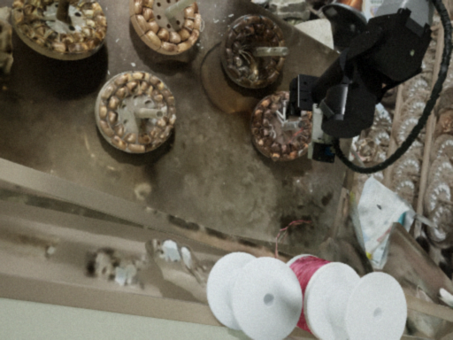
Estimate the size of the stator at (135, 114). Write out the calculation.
True span ≈ 14.2 cm
Endpoints: (135, 70), (135, 153)
Span in pixels = 153 - 70 = 83 px
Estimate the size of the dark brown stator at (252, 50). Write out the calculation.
True span ≈ 14.4 cm
Endpoints: (237, 83), (269, 18)
Span in pixels = √((269 - 237)² + (83 - 18)²) = 72 px
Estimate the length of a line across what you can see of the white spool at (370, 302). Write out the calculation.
True span ≈ 16.3 cm
Endpoints: (307, 302), (406, 302)
Span in pixels = 406 - 307 = 99 px
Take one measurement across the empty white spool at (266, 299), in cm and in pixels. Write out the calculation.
True span ≈ 16.7 cm
Endpoints: (207, 289), (302, 305)
Span in pixels = √((302 - 207)² + (305 - 289)²) = 96 px
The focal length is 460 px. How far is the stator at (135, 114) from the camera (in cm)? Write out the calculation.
Distance = focal length · true span / span in pixels = 460 · 14.2 / 83 = 78.7 cm
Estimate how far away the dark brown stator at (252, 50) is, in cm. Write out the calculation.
Distance = focal length · true span / span in pixels = 460 · 14.4 / 72 = 92.0 cm
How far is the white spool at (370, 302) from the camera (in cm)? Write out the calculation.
Distance = focal length · true span / span in pixels = 460 · 16.3 / 99 = 75.7 cm
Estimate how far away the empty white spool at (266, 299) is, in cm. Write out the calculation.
Distance = focal length · true span / span in pixels = 460 · 16.7 / 96 = 80.0 cm
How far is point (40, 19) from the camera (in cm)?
73.0
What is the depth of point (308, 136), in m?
0.969
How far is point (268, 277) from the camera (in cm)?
76.5
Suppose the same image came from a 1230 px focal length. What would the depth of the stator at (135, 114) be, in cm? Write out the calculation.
Distance = focal length · true span / span in pixels = 1230 · 14.2 / 83 = 210.4 cm
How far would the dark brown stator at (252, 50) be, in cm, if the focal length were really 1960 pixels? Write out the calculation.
Distance = focal length · true span / span in pixels = 1960 · 14.4 / 72 = 392.0 cm
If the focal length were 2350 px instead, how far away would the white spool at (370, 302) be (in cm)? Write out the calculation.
Distance = focal length · true span / span in pixels = 2350 · 16.3 / 99 = 386.9 cm
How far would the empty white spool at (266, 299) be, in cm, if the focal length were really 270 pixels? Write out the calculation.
Distance = focal length · true span / span in pixels = 270 · 16.7 / 96 = 47.0 cm
